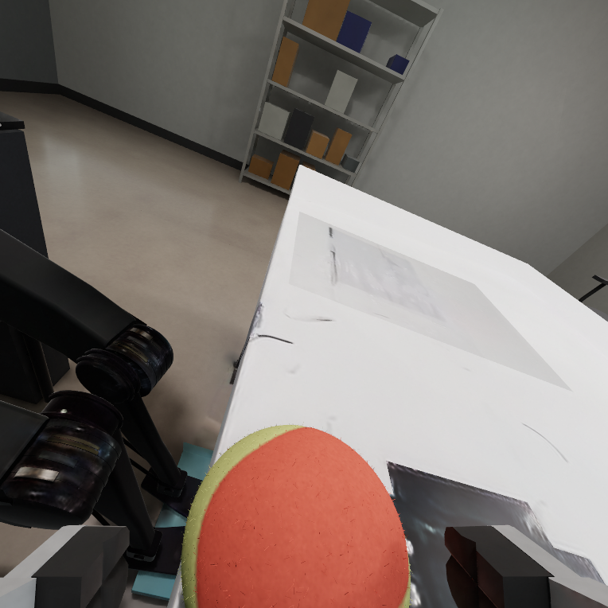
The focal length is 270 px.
Is the surface at column 380, row 348 or is the surface at column 131, row 574 the farther one from the camera? surface at column 131, row 574
Is the surface at column 295, row 542 or is the surface at column 46, row 485 the farther one from the camera? surface at column 46, row 485
Is the surface at column 79, row 500 or is the surface at column 44, row 246 the farther one from the camera? surface at column 44, row 246
What's the camera depth reading for the surface at column 289, row 475 in centimeters? Digits only. 6.7
Let me check the distance from the surface at column 79, row 500 to the surface at column 380, row 348. Answer in centimeters. Digits only. 33.7
